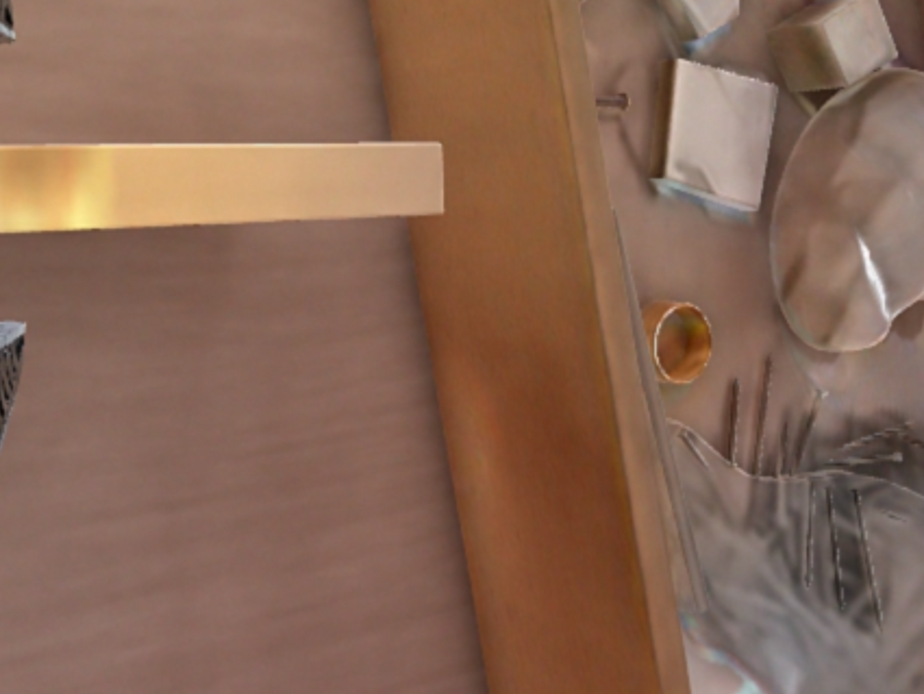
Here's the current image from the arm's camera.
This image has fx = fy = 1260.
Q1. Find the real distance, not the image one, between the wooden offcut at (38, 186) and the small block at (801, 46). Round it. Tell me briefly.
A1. Somewhere around 32 cm.

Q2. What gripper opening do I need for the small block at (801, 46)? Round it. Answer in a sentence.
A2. It's about 4 cm across.

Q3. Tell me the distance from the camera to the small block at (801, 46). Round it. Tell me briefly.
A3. Estimated at 46 cm.

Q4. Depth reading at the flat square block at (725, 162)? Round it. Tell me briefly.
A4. Around 44 cm.

